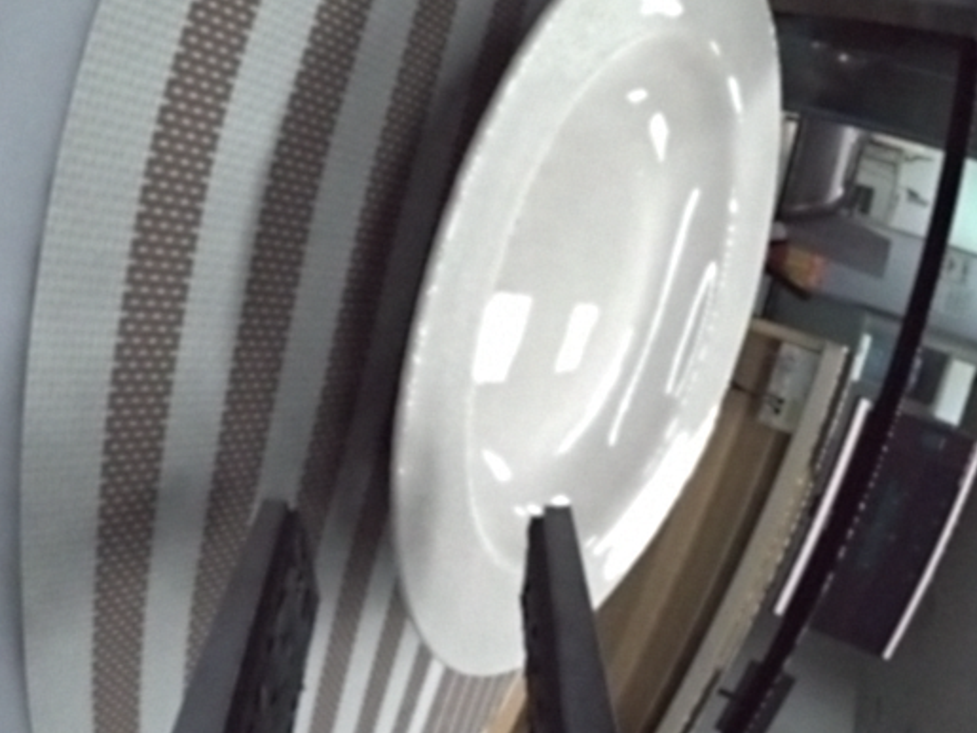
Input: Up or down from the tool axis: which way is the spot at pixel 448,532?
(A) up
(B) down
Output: (B) down
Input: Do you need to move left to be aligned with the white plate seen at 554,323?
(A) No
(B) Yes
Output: (A) No
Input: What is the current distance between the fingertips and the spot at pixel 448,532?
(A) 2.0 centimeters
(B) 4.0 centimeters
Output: (A) 2.0 centimeters
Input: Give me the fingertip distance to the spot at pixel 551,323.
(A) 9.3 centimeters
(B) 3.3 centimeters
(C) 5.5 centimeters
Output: (A) 9.3 centimeters
